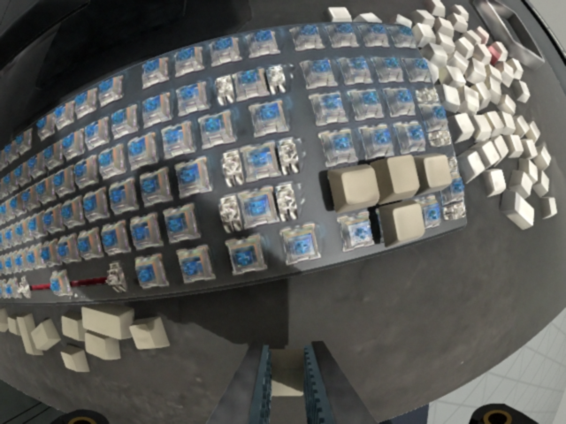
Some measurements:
Give me the side offset to the keycap @ (45,341), measured from the fingertips. [cm] Use signs: + is right. -17.8
how far to the small grey tray @ (493,29) from the fingertips
[cm] 36.0
Report the keycap @ (45,341)'s offset above or below the gripper's aim line in the tool frame. [cm] Count down as positive. +3.1
